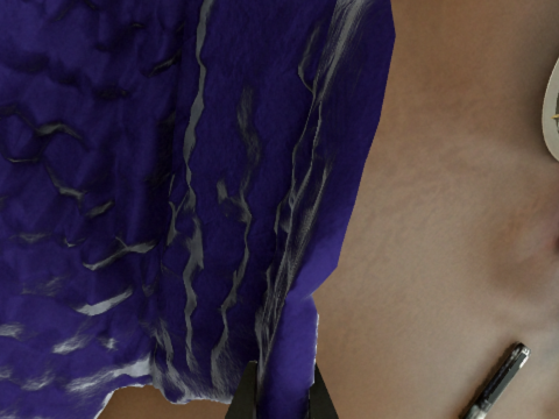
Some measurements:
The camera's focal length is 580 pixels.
Tell me which of the spot at pixel <139, 104> and the black pen seen at <489, 396> is more distant from the lens. black pen seen at <489, 396>
How far off is the spot at pixel <511, 174> from the black pen seen at <489, 396> in centimetres? Roughly is fine. 16
Please report the distance between the lens and the spot at pixel <119, 190>. I need it in centimetres. Roughly is fine. 20
